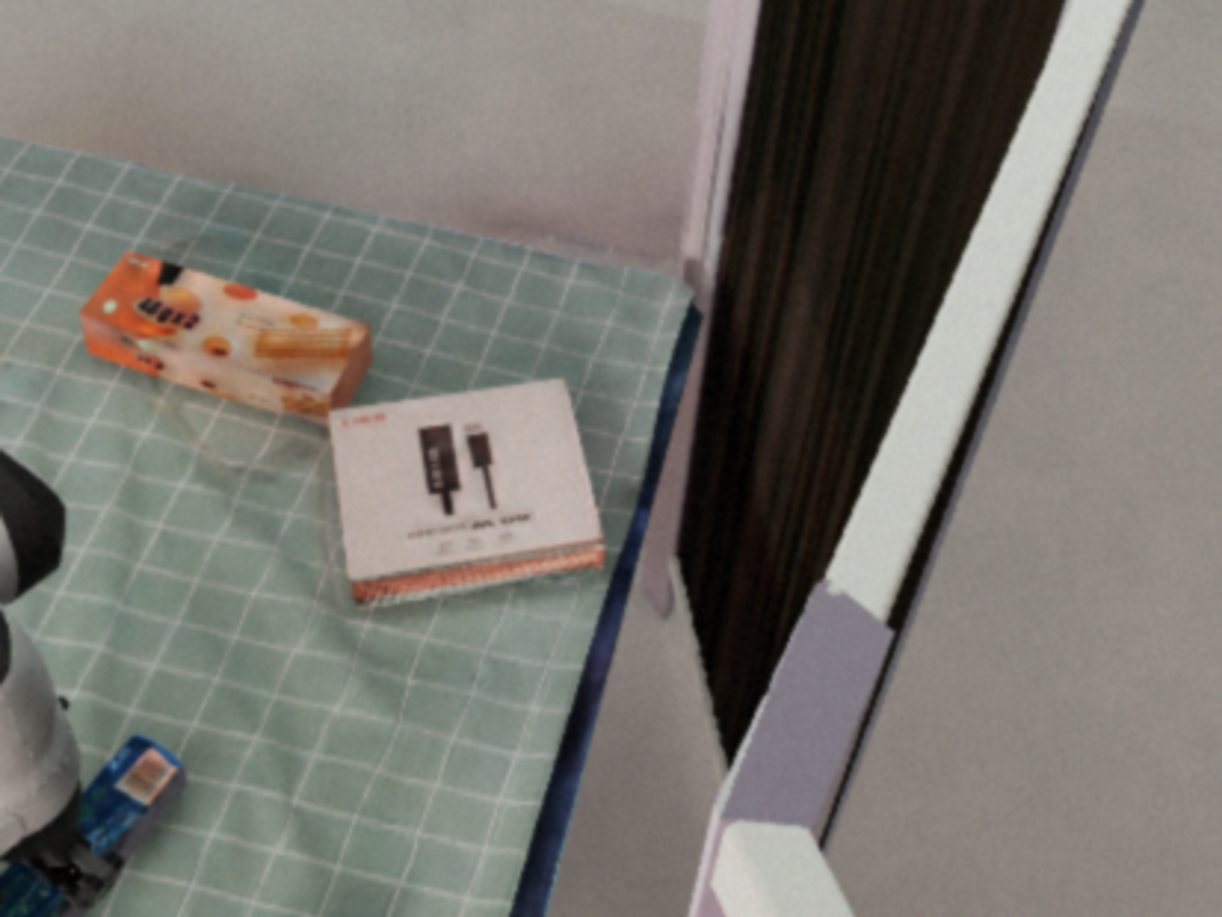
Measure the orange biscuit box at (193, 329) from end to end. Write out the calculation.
True size ≈ 22.9 cm
Edge pixels: (91, 298), (360, 380)
Size in the image = √((360 − 91)² + (380 − 298)²) = 281 px
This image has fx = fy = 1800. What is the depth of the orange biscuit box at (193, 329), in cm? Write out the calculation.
Depth = focal length × true size ÷ size in the image = 1800 × 22.9 ÷ 281 = 146.7 cm
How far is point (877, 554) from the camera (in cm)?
36.2
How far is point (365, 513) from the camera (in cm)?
144.1
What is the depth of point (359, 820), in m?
1.329
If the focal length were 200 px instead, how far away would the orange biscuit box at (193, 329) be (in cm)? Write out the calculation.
Depth = focal length × true size ÷ size in the image = 200 × 22.9 ÷ 281 = 16.3 cm
